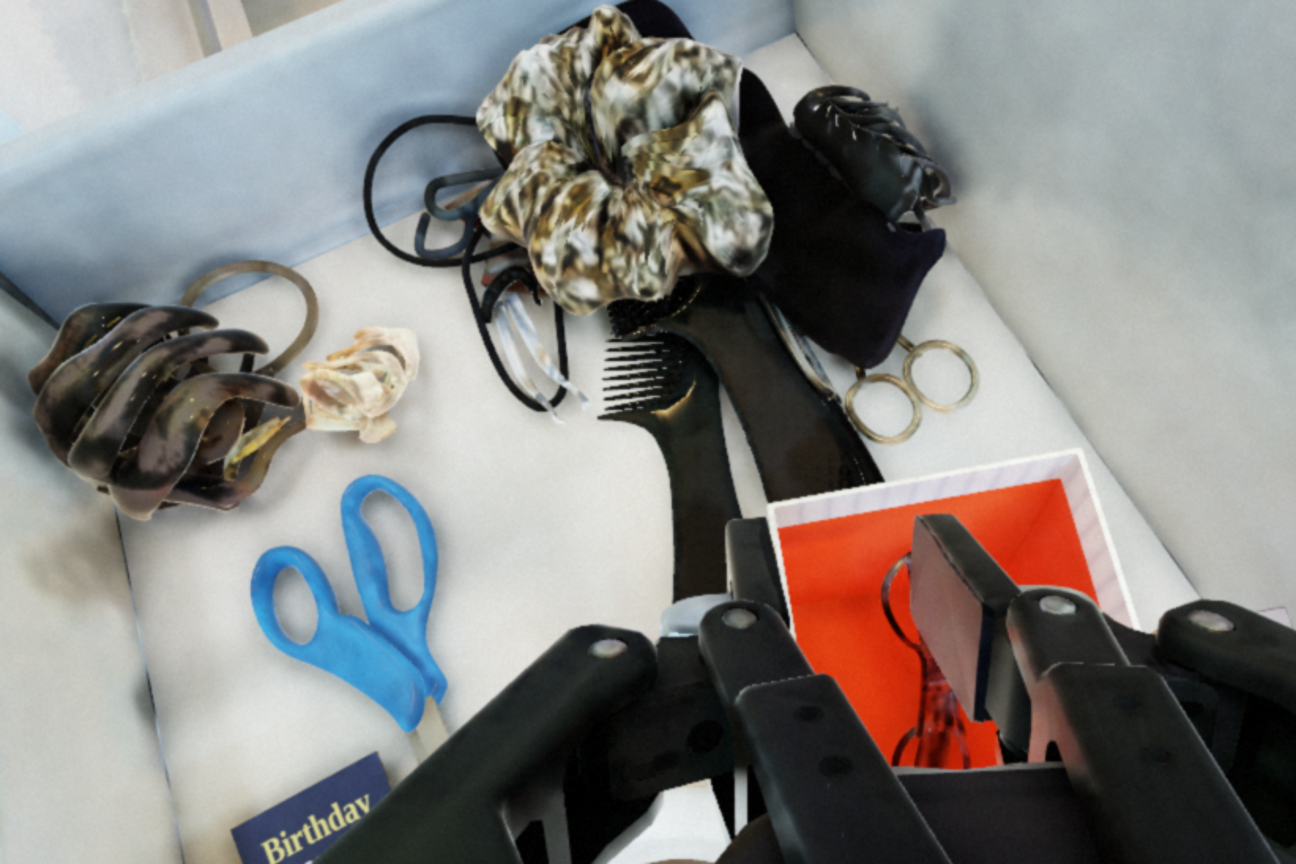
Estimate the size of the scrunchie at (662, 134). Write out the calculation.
Actual span ~ 9.1 cm
Opposite edges: (589, 27), (643, 300)
Apparent span = sqrt((643 - 589)**2 + (300 - 27)**2) = 278 px
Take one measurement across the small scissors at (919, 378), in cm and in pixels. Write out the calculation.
Actual span ~ 4.8 cm
Opposite edges: (848, 417), (967, 353)
Apparent span = sqrt((967 - 848)**2 + (417 - 353)**2) = 135 px
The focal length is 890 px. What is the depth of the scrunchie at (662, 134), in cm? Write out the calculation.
Distance from the camera = focal length * actual span / apparent span = 890 * 9.1 / 278 = 29.1 cm
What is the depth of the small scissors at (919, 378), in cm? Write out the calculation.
Distance from the camera = focal length * actual span / apparent span = 890 * 4.8 / 135 = 31.6 cm
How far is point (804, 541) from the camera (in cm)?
23.0
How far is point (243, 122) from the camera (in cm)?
32.3
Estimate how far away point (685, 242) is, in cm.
29.7
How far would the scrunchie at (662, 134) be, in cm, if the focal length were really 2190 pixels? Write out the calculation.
Distance from the camera = focal length * actual span / apparent span = 2190 * 9.1 / 278 = 71.7 cm
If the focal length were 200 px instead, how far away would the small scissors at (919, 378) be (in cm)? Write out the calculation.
Distance from the camera = focal length * actual span / apparent span = 200 * 4.8 / 135 = 7.1 cm
